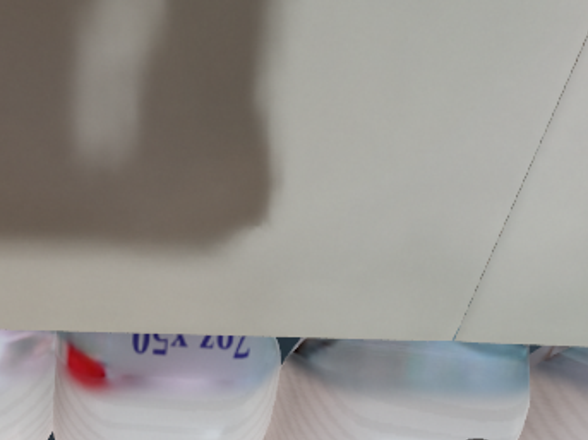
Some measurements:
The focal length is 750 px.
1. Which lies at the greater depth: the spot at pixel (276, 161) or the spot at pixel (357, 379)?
The spot at pixel (357, 379)
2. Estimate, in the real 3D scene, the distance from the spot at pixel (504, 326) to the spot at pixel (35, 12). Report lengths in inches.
5.3 inches
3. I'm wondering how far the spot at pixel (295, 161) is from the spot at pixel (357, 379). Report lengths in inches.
4.7 inches
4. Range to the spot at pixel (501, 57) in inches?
5.9 inches
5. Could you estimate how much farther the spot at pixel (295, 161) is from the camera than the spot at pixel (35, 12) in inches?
1.0 inches
